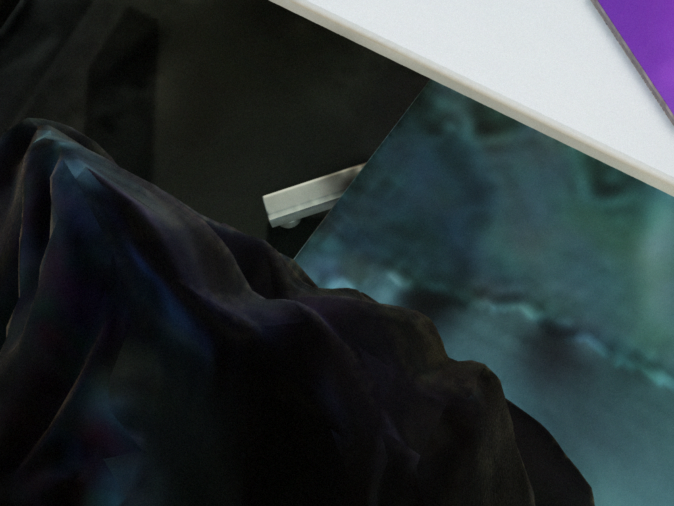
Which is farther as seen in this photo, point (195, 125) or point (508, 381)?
point (195, 125)

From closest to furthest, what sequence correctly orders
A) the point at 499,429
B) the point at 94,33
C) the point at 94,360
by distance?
the point at 94,360, the point at 499,429, the point at 94,33

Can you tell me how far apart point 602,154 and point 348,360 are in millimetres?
232

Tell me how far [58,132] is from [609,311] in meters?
0.494

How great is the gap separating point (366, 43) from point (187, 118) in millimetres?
809

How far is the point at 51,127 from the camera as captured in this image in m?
0.586

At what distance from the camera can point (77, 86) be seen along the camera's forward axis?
1.582 meters

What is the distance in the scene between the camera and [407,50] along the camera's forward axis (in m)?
0.763

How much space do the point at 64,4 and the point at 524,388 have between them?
830mm

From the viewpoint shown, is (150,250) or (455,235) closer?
(150,250)

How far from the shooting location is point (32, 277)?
519 mm

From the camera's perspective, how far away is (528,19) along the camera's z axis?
0.767m

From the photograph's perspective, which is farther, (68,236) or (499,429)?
(499,429)

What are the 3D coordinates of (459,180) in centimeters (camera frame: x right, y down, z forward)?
(8.0, -4.7, 101.3)

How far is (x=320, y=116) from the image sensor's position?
156.4cm

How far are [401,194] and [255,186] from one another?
54.3cm

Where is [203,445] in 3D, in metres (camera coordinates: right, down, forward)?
(-0.042, 0.060, 0.487)

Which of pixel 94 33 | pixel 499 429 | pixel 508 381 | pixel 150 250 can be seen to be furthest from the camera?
pixel 94 33

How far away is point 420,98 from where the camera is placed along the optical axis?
3.377ft

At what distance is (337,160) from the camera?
60.88 inches

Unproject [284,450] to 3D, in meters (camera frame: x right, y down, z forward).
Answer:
(-0.018, 0.066, 0.520)

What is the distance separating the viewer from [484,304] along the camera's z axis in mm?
991

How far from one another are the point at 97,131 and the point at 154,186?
1.014 m
